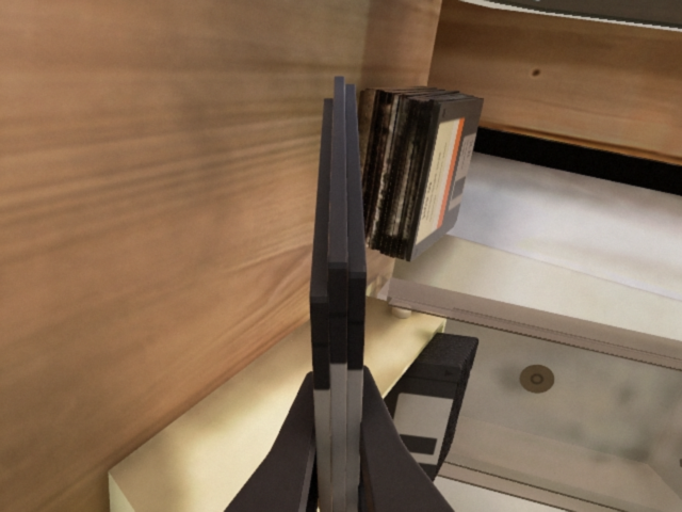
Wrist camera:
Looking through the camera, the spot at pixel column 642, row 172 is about 25 inches away.
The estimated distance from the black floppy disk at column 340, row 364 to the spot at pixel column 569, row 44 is 25 inches.
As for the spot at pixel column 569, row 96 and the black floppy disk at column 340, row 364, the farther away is the spot at pixel column 569, row 96.
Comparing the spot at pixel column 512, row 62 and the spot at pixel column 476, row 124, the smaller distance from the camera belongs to the spot at pixel column 476, row 124.
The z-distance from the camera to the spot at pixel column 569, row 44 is 24 inches.
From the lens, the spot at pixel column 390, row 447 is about 4 inches away.
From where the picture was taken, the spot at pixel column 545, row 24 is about 24 inches away.
